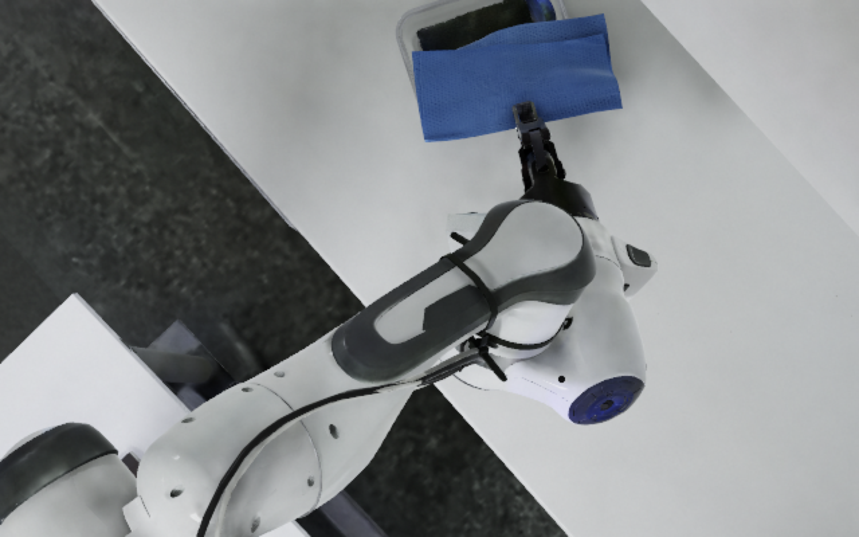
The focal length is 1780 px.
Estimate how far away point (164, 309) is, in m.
2.739
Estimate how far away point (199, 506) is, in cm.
125.2
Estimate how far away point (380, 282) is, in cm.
182.9
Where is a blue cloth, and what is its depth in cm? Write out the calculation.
Location: (483, 81)
Edge pixels: (416, 96), (610, 58)
Apparent size = √((610 - 416)² + (96 - 58)²) = 198 px
Actual size ≈ 19.8 cm
Depth = focal length · actual size / apparent size = 1780 · 19.8 / 198 = 178.0 cm
